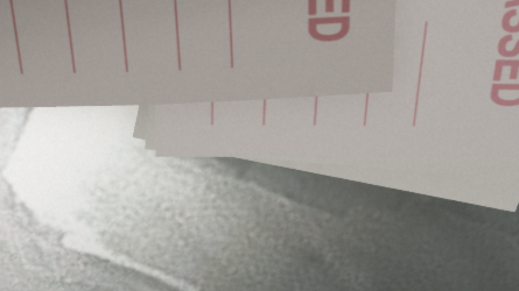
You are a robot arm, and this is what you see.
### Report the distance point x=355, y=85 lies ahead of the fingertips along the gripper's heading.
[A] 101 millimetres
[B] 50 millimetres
A

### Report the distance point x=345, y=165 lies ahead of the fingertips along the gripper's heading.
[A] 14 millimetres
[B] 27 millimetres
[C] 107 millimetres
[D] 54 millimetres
C

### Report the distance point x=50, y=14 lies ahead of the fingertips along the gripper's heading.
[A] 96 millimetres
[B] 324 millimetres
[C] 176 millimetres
A

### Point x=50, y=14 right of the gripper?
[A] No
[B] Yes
A

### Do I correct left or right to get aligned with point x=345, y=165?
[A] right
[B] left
A

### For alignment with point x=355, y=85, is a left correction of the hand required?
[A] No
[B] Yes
A

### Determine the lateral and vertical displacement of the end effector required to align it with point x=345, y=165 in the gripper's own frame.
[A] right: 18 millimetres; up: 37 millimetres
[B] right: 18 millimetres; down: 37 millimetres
B

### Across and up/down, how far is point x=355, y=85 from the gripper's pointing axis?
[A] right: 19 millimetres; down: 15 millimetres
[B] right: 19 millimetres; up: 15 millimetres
A

